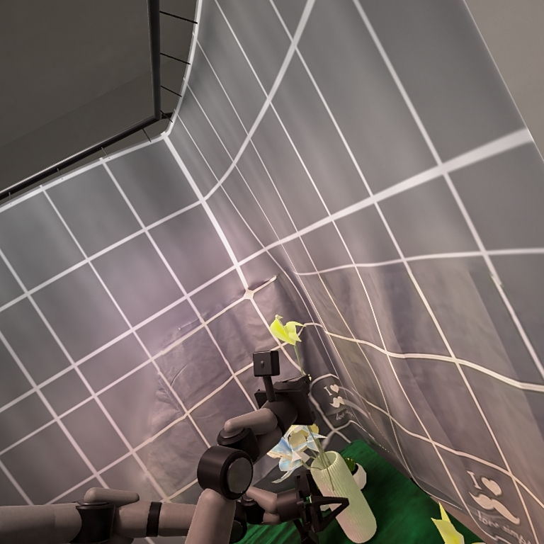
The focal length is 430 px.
Give me the depth of the yellow lily @ 290,336. A rough figure will do.
Answer:
0.76 m
Give me the depth of point 133,132. A rough figure will do.
Answer:
1.12 m
Give me the depth of point 484,3. A rough figure will do.
Answer:
1.35 m
Give me the depth of point 17,525. A rough figure will do.
Answer:
0.72 m
Give me the depth of the blue lily @ 287,462. A rough figure will do.
Answer:
0.88 m
Give me the depth of point 413,494. A rough figure will do.
Answer:
0.93 m
